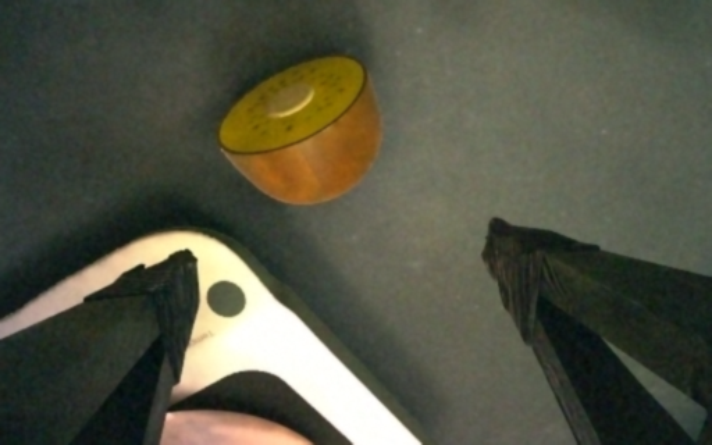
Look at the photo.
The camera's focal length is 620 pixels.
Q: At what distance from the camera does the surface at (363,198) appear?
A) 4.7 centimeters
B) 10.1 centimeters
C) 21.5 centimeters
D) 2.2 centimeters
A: C
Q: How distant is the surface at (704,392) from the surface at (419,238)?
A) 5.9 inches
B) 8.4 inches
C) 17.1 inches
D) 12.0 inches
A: A
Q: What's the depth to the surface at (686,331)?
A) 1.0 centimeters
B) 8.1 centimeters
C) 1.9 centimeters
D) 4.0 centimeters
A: B
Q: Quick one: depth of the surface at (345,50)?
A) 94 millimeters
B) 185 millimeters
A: B
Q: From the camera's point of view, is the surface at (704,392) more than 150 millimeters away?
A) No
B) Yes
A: A
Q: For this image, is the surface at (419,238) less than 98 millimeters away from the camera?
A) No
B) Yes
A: A
